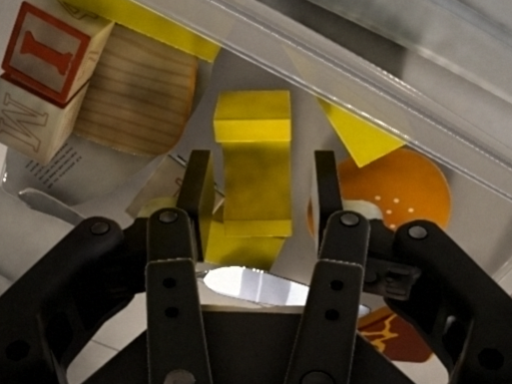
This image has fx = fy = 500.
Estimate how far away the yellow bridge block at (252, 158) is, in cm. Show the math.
Physical size ≈ 6.4 cm
Edge pixels: (252, 90), (253, 236)
Size in the image = √((253 - 252)² + (236 - 90)²) = 146 px
Depth = focal length · physical size / size in the image = 500 · 6.4 / 146 = 21.9 cm
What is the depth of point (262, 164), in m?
0.22
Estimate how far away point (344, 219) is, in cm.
13.4
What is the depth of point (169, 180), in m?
0.20
